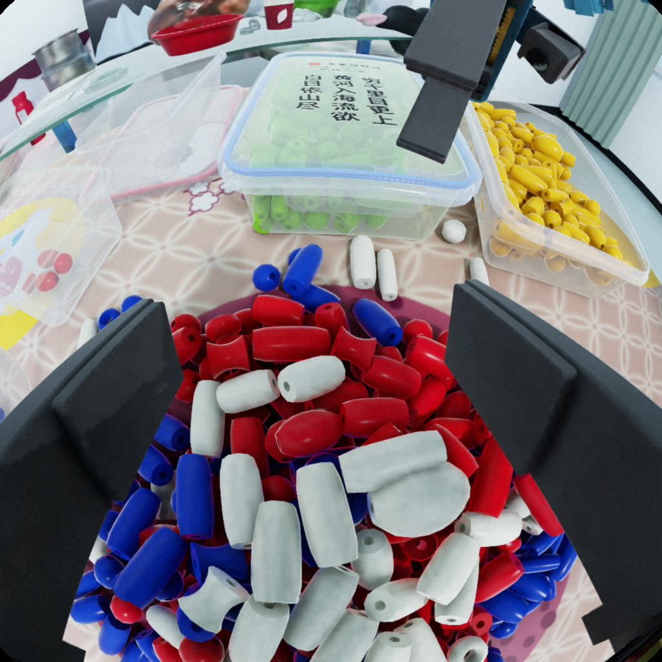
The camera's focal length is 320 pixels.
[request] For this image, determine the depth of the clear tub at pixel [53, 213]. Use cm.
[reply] 19.9 centimetres.
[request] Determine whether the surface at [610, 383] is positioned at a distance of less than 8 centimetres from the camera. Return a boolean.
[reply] True
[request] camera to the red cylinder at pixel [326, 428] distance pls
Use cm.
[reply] 10.3 centimetres.
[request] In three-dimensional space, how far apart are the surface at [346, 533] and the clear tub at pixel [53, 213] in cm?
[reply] 33.4 centimetres.
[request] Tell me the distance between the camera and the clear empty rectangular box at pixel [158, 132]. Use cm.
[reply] 15.6 centimetres.
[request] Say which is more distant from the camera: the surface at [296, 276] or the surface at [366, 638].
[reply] The surface at [296, 276].
